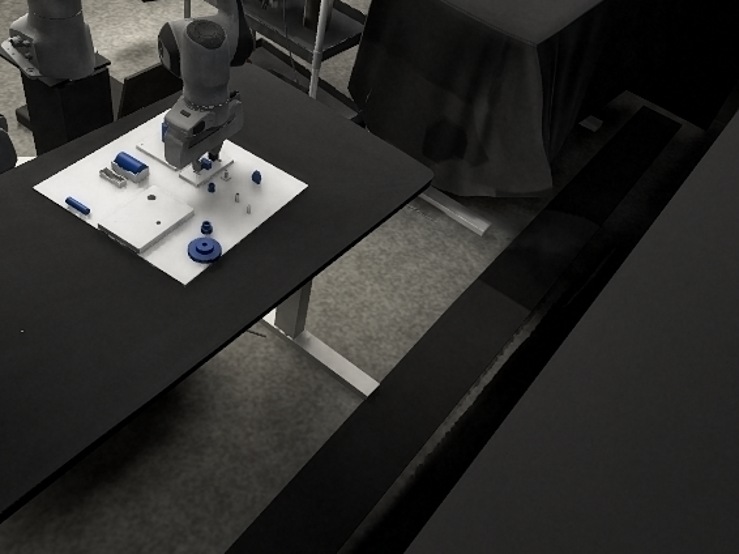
The spot at (554, 25) is more remote from the camera than the white task board located at (129, 209) by 0.9 meters.
The spot at (458, 75) is more remote from the camera than the spot at (273, 178) by 0.8 meters.
The black strip located at (453, 353) is more remote from the camera than the spot at (103, 352) by 1.1 meters.
The spot at (304, 84) is more remote from the camera than the spot at (468, 175) by 0.5 meters.
